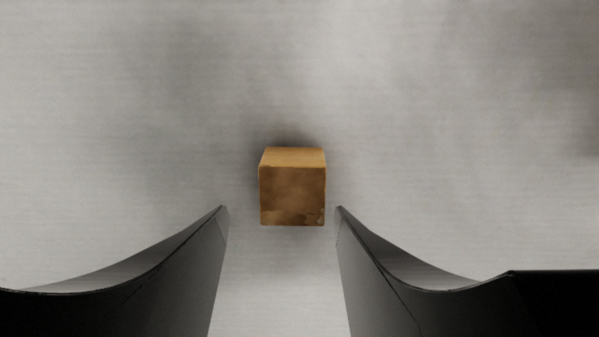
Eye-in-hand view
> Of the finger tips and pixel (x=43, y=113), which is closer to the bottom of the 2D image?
The finger tips
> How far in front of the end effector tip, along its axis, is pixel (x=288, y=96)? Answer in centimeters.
4.5 cm
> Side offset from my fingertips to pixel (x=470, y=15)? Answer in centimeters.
Right by 8.5 cm
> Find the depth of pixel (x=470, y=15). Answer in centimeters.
14.0 cm
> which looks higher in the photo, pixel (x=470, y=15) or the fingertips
Pixel (x=470, y=15)
